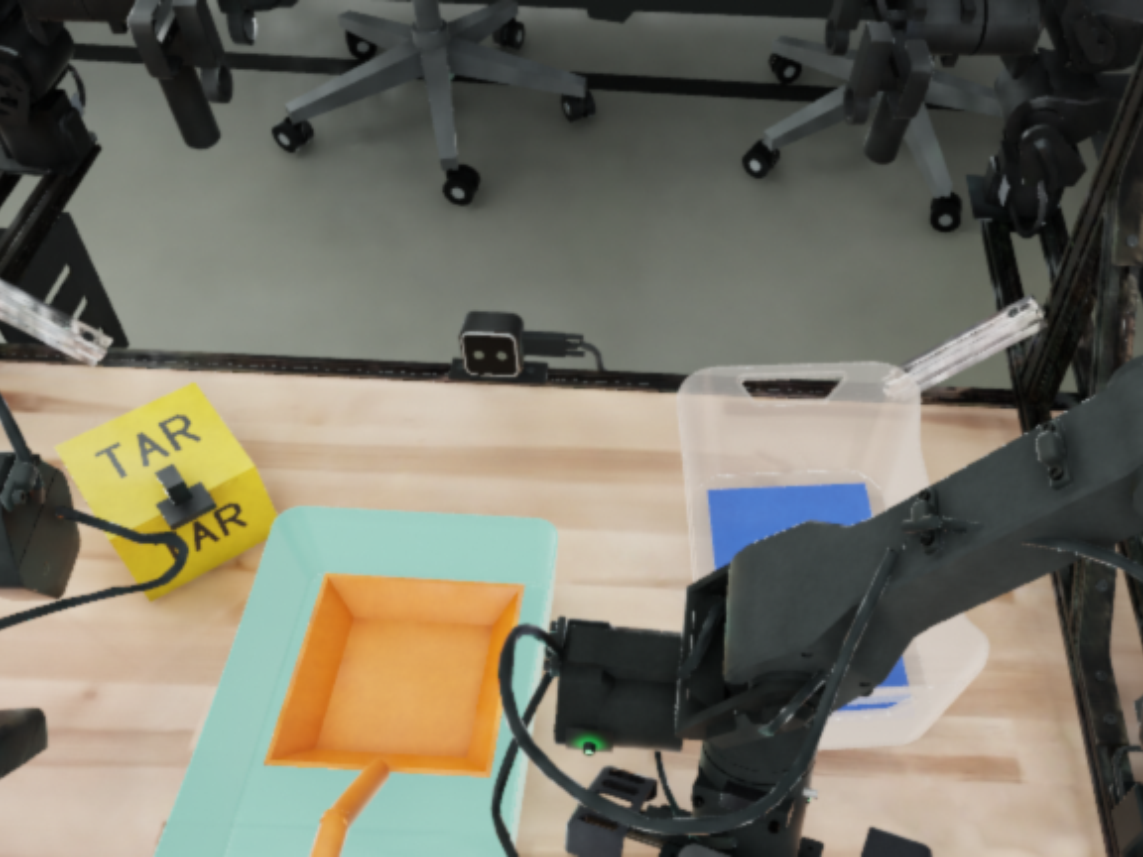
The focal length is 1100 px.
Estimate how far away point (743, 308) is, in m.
2.17
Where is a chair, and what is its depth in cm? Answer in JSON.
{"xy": [457, 179], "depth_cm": 228.0}
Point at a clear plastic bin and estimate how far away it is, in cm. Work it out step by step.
Position in the image: (717, 405)
Opposite edges: (684, 476), (922, 454)
Span in the image = √((922 − 684)² + (476 − 454)²) = 239 px
Actual span ≈ 17.3 cm
Depth = focal length × actual span ÷ span in the image = 1100 × 17.3 ÷ 239 = 79.6 cm
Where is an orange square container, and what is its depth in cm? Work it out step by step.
Position in the image: (433, 651)
Opposite edges: (286, 696), (498, 735)
Span in the image = √((498 − 286)² + (735 − 696)²) = 216 px
Actual span ≈ 13.4 cm
Depth = focal length × actual span ÷ span in the image = 1100 × 13.4 ÷ 216 = 68.2 cm
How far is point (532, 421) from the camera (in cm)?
86.3
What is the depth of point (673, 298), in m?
2.17
